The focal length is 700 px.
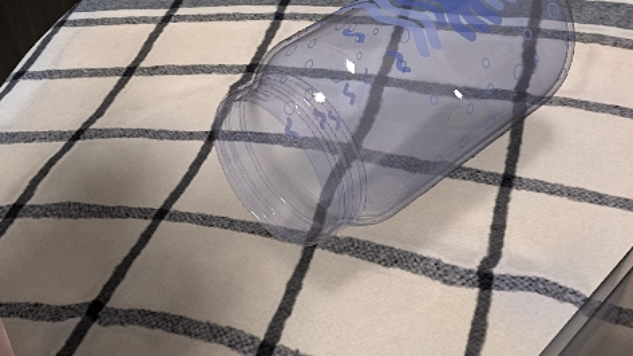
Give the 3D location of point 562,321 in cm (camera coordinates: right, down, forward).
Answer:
(7.4, 4.5, 23.1)

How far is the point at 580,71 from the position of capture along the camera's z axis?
33.4cm

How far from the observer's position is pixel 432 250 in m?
0.26

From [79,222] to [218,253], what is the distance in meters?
0.06

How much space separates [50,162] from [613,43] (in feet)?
0.84

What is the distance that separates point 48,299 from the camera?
23.5 centimetres

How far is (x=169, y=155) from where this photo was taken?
29.8 cm

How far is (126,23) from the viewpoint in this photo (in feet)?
1.26

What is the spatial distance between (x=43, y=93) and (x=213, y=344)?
0.18m

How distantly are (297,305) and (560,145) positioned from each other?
0.13 metres

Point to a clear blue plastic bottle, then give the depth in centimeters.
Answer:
[284,154], 27.6 centimeters

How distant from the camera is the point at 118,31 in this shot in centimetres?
37.9

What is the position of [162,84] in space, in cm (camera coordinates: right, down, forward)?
(-7.5, -4.5, 33.8)

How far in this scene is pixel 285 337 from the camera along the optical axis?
22.7 cm

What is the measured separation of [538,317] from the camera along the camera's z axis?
0.761 feet
